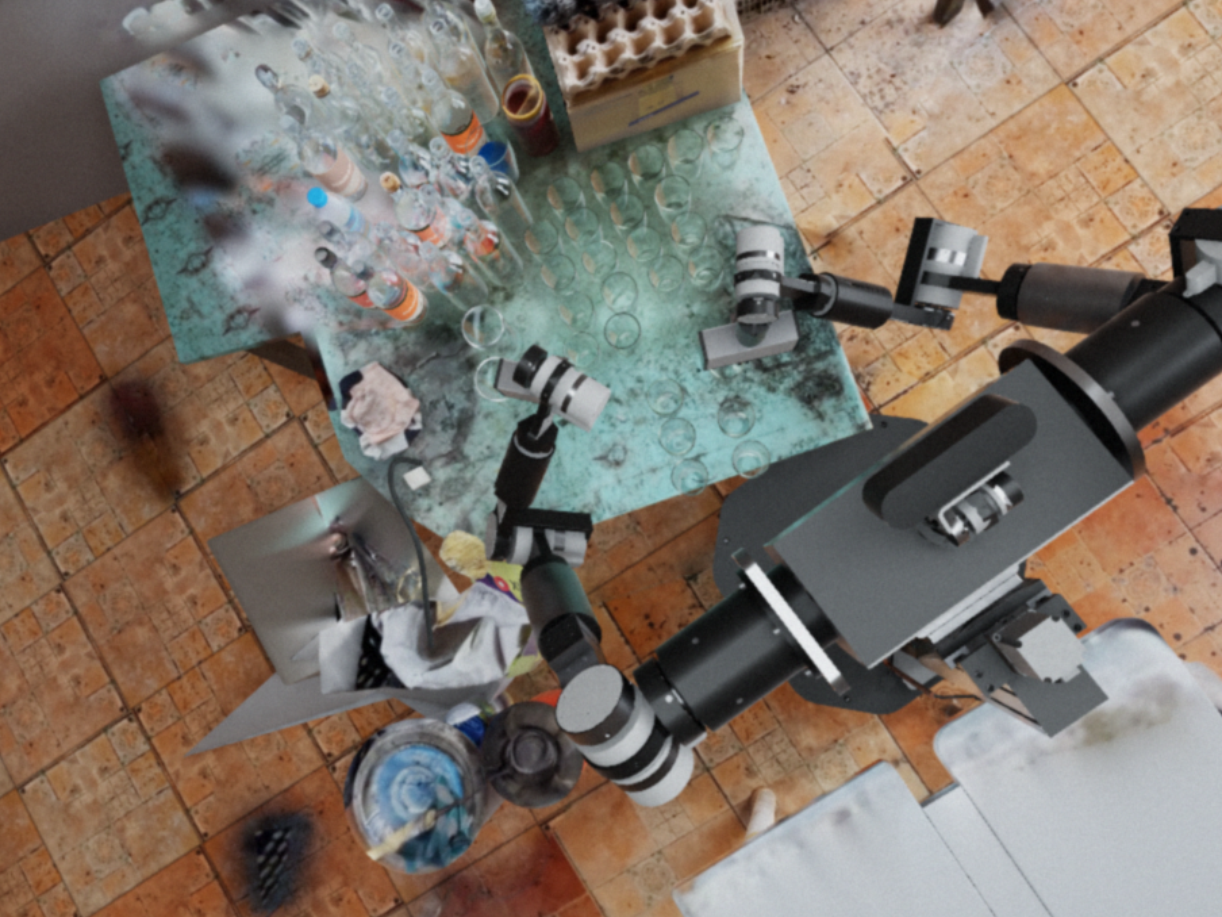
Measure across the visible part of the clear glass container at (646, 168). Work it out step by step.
True span ≈ 9.8 cm
Edge pixels: (646, 143), (646, 197)
Span in pixels = 197 − 143 = 54 px
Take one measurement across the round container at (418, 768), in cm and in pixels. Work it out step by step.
True span ≈ 32.6 cm
Edge pixels: (362, 847), (473, 741)
Span in pixels = √((473 − 362)² + (847 − 741)²) = 153 px
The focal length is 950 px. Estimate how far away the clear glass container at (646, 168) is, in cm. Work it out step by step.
Depth = focal length × true span / span in pixels = 950 × 9.8 / 54 = 172.4 cm
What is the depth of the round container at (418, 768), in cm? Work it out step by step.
Depth = focal length × true span / span in pixels = 950 × 32.6 / 153 = 202.4 cm
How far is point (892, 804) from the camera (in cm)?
152.5
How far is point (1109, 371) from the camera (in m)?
1.034
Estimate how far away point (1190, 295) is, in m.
1.036
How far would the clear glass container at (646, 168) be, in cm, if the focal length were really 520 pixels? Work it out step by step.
Depth = focal length × true span / span in pixels = 520 × 9.8 / 54 = 94.4 cm
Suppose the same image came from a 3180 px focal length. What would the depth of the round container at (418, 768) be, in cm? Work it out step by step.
Depth = focal length × true span / span in pixels = 3180 × 32.6 / 153 = 677.6 cm
